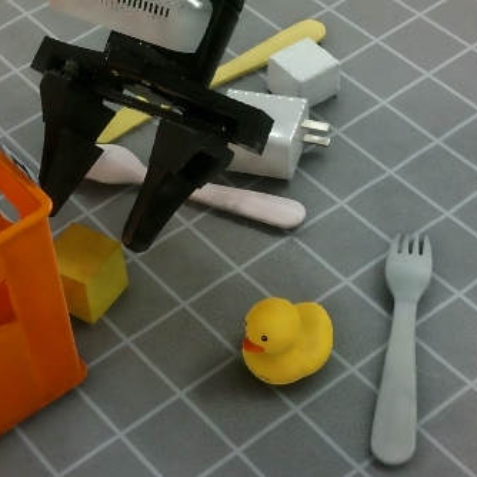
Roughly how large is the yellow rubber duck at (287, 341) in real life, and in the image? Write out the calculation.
Actual span ~ 4.7 cm
Opposite edges: (245, 337), (331, 347)
Apparent span = sqrt((331 - 245)**2 + (347 - 337)**2) = 87 px
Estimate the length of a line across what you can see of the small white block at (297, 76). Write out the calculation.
Actual span ~ 4.8 cm
Opposite edges: (270, 91), (335, 58)
Apparent span = sqrt((335 - 270)**2 + (91 - 58)**2) = 73 px
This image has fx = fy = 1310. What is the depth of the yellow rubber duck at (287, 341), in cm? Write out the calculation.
Distance = focal length * actual span / apparent span = 1310 * 4.7 / 87 = 70.8 cm
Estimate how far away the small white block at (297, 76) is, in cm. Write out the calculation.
Distance = focal length * actual span / apparent span = 1310 * 4.8 / 73 = 86.1 cm
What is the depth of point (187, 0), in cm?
61.3
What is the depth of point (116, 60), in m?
0.676
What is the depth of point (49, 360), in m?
0.673
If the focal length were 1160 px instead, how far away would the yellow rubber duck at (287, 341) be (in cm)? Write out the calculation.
Distance = focal length * actual span / apparent span = 1160 * 4.7 / 87 = 62.7 cm
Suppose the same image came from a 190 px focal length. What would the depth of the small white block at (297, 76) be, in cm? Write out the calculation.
Distance = focal length * actual span / apparent span = 190 * 4.8 / 73 = 12.5 cm
